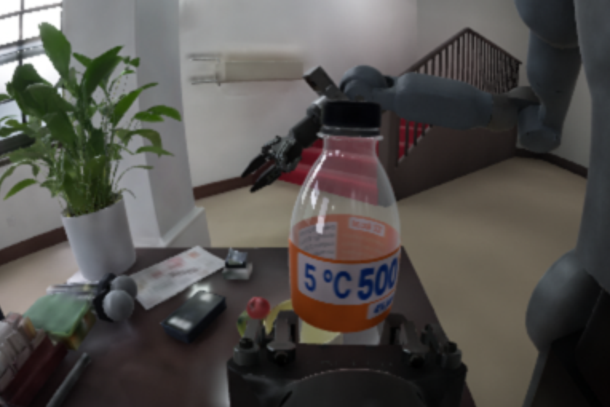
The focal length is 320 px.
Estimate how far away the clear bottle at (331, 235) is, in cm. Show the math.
Real span ≈ 5.8 cm
Opposite edges: (289, 235), (400, 235)
Span in pixels = 400 − 289 = 111 px
Depth = focal length × real span ÷ span in pixels = 320 × 5.8 ÷ 111 = 16.7 cm
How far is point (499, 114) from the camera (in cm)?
50.8
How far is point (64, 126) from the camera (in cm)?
42.0
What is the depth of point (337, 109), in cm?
14.2
